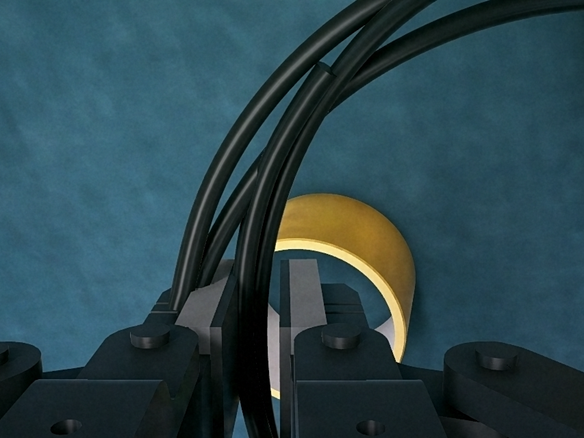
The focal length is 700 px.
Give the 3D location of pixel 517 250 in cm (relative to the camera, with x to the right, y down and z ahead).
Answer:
(10.5, 1.4, 32.3)

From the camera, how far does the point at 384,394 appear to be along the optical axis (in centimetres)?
6.4

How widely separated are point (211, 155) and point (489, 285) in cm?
14.8

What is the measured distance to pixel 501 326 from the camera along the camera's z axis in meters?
0.340

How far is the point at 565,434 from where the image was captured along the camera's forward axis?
68 millimetres

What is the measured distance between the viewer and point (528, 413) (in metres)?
0.072

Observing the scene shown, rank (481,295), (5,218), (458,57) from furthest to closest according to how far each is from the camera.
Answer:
1. (5,218)
2. (481,295)
3. (458,57)

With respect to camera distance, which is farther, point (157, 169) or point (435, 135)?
point (157, 169)

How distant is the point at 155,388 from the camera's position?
65 mm

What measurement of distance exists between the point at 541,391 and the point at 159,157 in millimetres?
292

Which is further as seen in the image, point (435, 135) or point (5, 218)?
point (5, 218)

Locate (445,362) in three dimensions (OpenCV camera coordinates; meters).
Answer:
(0.018, 0.017, 0.082)

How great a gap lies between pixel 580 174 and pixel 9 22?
10.79 inches

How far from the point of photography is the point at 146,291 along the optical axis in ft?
1.256

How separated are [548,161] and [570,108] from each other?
0.024 metres

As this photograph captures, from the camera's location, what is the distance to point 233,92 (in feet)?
1.065

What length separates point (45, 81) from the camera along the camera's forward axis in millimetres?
345

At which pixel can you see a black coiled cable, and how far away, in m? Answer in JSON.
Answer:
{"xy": [248, 197], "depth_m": 0.115}
